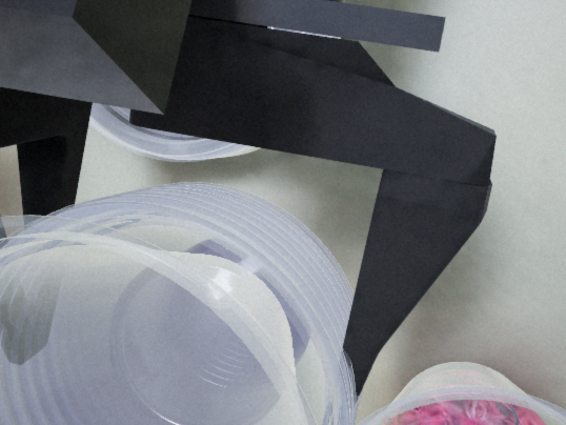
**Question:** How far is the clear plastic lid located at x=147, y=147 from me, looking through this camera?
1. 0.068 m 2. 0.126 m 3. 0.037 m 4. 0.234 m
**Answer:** 4

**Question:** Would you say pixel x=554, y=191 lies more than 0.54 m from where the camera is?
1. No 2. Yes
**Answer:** 1

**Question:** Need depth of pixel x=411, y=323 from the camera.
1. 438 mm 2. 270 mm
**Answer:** 2

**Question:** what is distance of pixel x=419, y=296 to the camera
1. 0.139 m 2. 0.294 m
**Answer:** 1

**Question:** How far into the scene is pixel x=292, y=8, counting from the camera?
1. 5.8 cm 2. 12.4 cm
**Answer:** 2

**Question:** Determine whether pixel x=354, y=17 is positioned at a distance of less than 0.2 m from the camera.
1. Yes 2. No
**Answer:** 1

